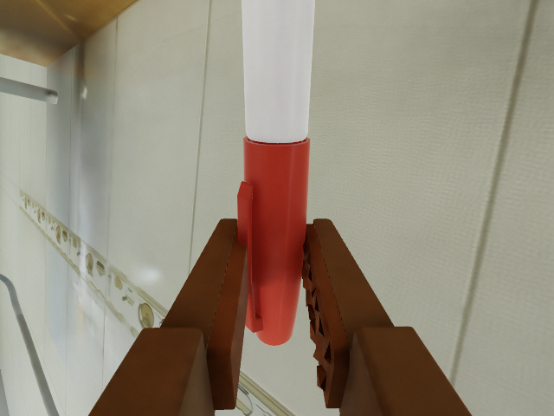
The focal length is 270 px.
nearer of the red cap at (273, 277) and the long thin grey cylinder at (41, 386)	The red cap.
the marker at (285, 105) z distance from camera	4.6 cm.
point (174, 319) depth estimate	3.8 cm.
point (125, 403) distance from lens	2.4 cm.
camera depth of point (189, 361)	2.8 cm.
